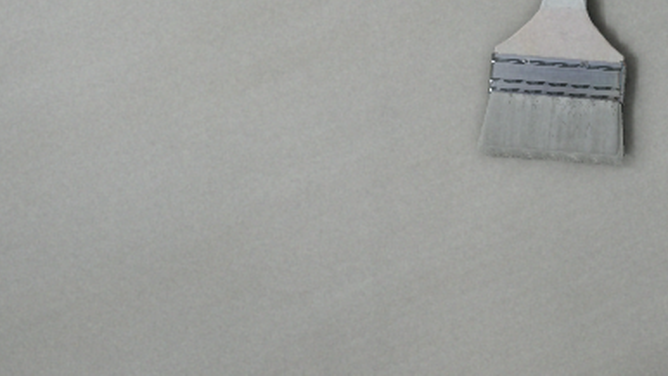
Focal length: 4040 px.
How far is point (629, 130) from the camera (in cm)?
279.7
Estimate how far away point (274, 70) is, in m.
2.81
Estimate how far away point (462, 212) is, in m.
2.78
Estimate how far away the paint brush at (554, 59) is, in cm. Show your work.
True span ≈ 9.4 cm
Edges: (491, 54), (626, 65)
Apparent span = √((626 − 491)² + (65 − 54)²) = 135 px
Distance = focal length × true span / apparent span = 4040 × 9.4 / 135 = 281.3 cm
